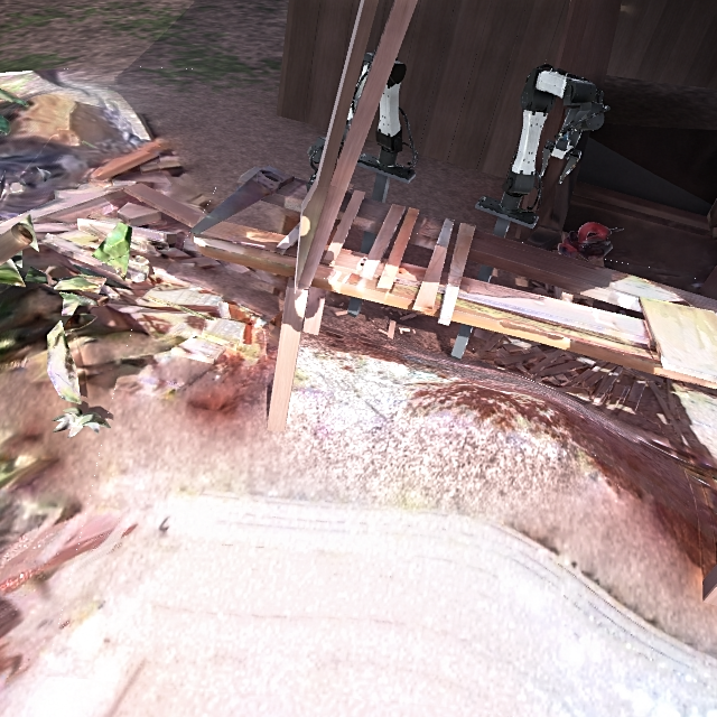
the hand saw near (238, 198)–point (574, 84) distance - 1.06 metres
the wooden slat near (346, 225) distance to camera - 2.27 metres
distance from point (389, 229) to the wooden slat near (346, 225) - 0.14 metres
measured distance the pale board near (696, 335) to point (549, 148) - 0.70 metres
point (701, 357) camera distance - 2.02 metres
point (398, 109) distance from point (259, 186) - 0.53 metres
